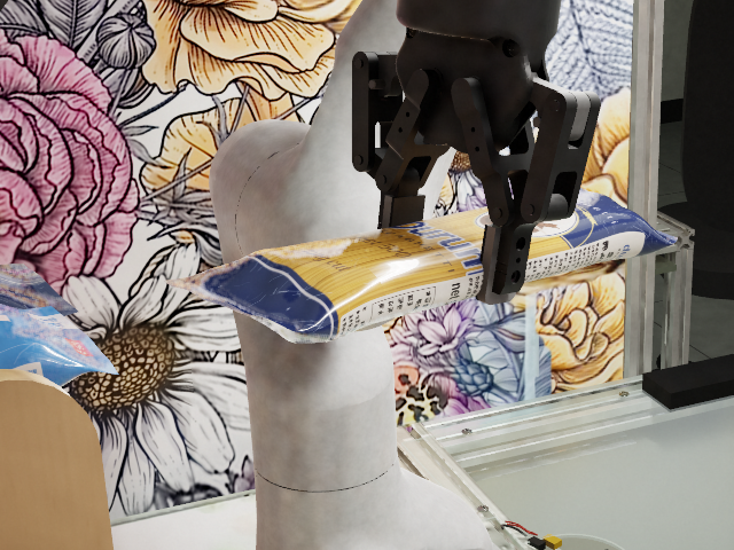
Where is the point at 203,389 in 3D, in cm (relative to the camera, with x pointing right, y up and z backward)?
(-16.0, -11.2, -133.6)

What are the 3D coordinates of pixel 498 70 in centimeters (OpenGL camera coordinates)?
(5.9, 9.2, -60.9)

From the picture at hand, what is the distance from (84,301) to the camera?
49.75 inches

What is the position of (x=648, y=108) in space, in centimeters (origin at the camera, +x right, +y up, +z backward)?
(29.5, 17.5, -142.9)

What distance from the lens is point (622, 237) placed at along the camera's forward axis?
0.70 metres

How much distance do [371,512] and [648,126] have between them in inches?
24.24

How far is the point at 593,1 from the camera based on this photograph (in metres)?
1.35

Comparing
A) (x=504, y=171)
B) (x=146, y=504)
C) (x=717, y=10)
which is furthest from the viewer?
(x=717, y=10)

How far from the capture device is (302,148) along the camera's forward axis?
902mm

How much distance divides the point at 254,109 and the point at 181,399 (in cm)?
29.3

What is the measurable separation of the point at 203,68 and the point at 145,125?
0.07 meters

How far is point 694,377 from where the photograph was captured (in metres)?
1.46

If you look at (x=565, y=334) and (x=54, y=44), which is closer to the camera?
(x=54, y=44)

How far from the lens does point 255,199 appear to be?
922mm

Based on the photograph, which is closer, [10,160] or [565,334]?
[10,160]

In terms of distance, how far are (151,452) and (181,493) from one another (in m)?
0.06

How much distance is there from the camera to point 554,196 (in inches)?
23.98

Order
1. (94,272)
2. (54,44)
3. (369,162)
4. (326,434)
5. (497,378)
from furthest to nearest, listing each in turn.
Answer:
(497,378) > (94,272) > (54,44) > (326,434) > (369,162)

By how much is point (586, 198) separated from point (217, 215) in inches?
14.29

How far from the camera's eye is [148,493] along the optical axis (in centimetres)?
135.1

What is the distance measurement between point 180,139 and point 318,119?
1.210 ft

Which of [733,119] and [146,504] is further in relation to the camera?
[733,119]

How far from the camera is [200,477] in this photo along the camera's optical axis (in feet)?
4.48
